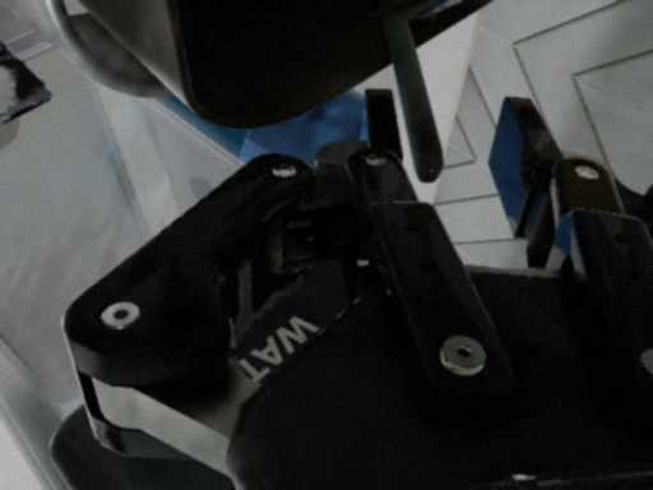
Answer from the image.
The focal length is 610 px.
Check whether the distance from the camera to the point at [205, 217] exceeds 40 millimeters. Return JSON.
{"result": true}
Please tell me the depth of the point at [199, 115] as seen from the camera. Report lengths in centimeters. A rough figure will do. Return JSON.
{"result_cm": 15}
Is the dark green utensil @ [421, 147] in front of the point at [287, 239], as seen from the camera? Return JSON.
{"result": false}
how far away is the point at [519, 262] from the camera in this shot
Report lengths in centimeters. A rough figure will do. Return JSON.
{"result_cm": 73}
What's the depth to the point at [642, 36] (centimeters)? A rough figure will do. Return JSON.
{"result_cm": 49}
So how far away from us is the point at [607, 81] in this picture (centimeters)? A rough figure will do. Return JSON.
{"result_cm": 53}
